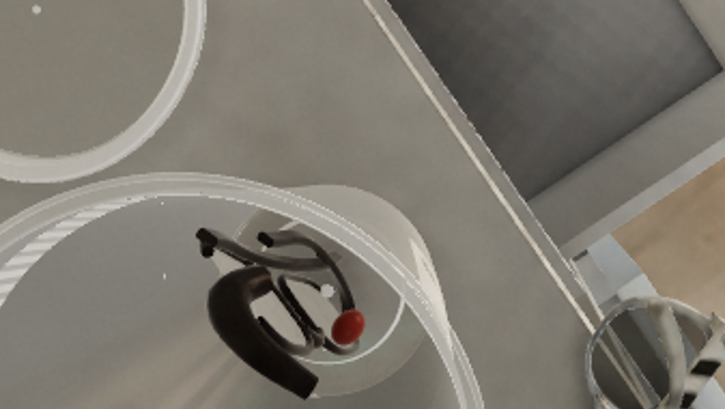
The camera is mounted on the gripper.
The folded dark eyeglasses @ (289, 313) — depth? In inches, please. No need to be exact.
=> 9 inches
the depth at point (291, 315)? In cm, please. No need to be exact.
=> 22 centimeters
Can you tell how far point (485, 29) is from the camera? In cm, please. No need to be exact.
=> 73 centimeters
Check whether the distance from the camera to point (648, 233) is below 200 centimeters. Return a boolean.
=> true
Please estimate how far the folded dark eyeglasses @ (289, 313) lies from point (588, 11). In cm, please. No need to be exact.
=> 59 centimeters
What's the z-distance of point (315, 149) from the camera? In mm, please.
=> 282 millimeters
